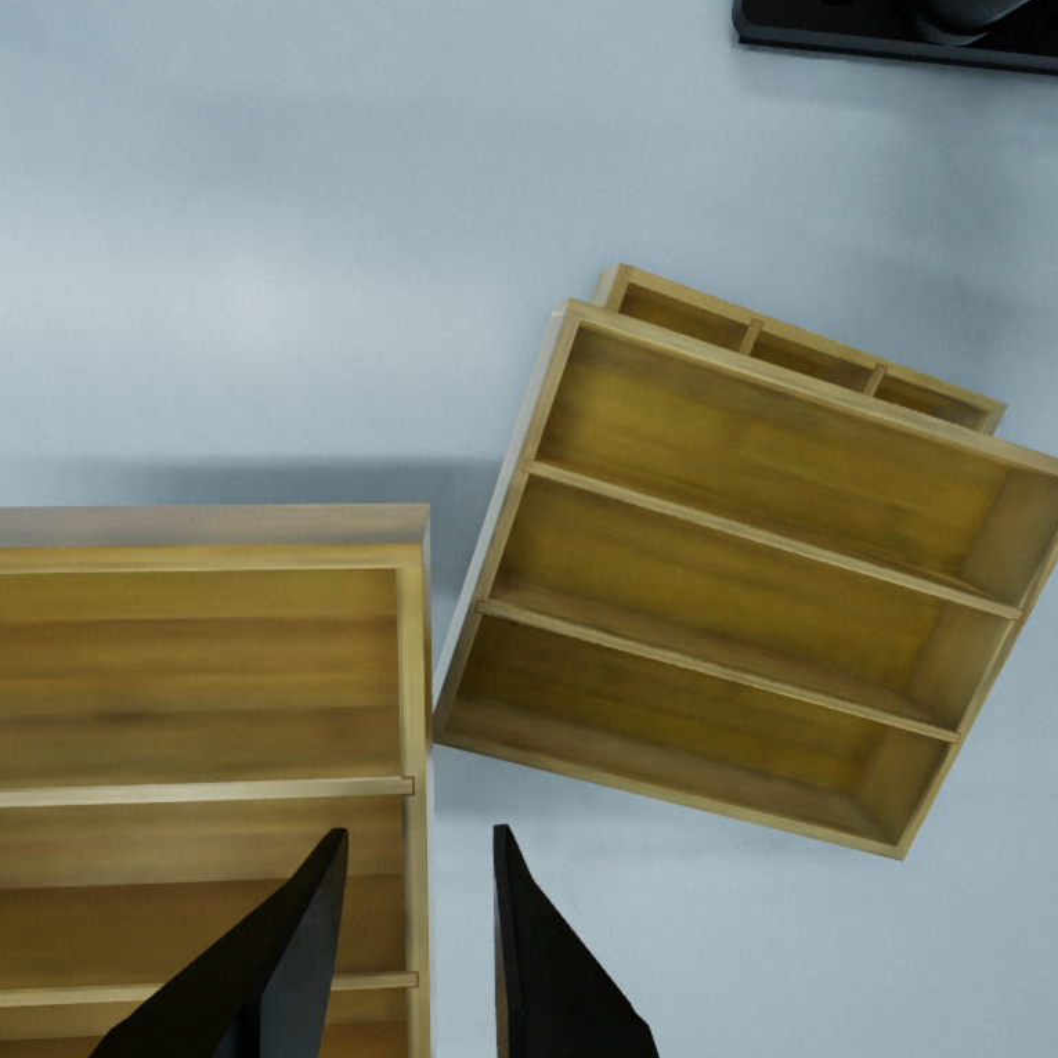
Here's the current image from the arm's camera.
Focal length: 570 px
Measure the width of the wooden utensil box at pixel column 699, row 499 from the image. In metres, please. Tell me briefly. Measured across, the wooden utensil box at pixel column 699, row 499 comes to 0.257 m.
